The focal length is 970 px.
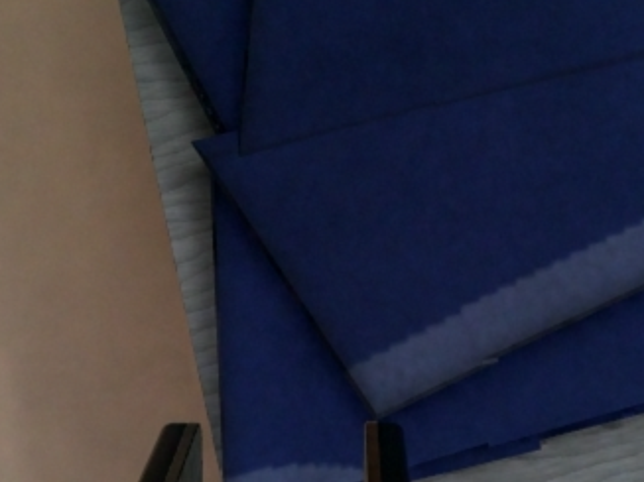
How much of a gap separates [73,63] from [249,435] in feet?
0.568

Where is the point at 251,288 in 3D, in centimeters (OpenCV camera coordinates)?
(-1.8, 1.2, 24.2)

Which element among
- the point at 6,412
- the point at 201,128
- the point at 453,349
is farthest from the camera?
the point at 6,412

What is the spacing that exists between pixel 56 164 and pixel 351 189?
5.47 inches

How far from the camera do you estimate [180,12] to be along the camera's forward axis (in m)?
0.259

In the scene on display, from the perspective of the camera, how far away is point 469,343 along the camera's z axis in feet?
0.769

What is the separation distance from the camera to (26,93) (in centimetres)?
34.5

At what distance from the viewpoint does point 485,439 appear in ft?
0.772

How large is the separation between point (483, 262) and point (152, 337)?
13.3 cm

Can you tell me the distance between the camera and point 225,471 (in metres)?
0.233

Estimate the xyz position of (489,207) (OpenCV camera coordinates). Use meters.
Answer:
(0.042, -0.008, 0.242)

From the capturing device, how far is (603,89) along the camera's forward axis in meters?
0.249

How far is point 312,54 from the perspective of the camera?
251 millimetres

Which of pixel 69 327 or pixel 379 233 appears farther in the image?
pixel 69 327

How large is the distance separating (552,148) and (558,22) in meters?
0.034

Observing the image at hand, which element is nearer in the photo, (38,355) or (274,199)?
(274,199)

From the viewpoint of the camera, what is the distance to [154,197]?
0.336 metres

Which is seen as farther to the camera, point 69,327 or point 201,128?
point 69,327

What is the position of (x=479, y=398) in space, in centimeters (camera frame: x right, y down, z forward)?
(3.9, 3.9, 23.6)

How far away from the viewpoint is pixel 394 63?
25.1cm

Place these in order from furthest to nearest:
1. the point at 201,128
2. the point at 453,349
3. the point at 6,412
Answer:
the point at 6,412
the point at 201,128
the point at 453,349
